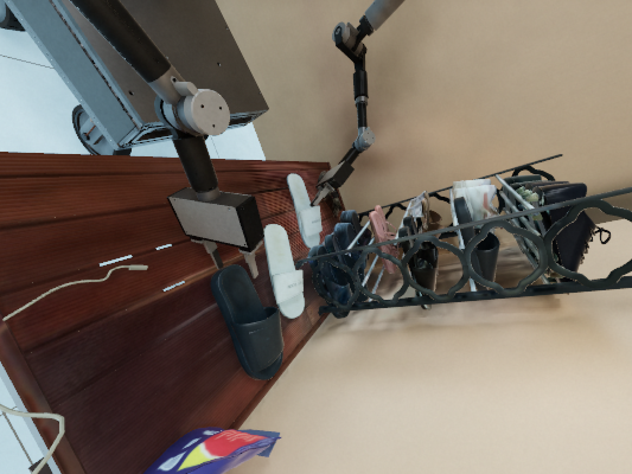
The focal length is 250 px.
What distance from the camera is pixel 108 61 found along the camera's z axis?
497 millimetres

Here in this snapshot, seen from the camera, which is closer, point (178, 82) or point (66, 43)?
point (178, 82)

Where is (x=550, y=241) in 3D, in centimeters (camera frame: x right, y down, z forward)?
(46.5, 0.9, 46.5)

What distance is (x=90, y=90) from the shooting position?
1.740ft

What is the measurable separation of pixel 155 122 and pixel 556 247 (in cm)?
88.8

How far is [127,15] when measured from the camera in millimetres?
244

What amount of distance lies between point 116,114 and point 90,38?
0.416 feet

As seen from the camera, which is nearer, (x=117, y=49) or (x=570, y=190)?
(x=117, y=49)

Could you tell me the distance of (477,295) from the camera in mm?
568

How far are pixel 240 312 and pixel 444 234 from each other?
81.0 cm

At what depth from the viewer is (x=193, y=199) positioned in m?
0.42

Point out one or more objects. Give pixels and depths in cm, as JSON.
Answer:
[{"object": "black slide", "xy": [234, 298], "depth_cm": 53.5}, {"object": "white slide", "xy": [297, 187], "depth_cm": 89.4}]

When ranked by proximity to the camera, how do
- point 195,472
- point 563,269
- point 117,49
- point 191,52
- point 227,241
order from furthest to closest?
point 191,52
point 563,269
point 227,241
point 195,472
point 117,49

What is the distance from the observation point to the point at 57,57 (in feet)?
1.71

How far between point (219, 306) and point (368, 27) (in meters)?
0.97

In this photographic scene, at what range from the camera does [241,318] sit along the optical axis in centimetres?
54.3

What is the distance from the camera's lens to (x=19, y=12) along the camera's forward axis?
50.4 cm

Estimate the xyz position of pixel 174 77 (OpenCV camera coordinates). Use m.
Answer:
(-0.158, -0.180, 0.286)
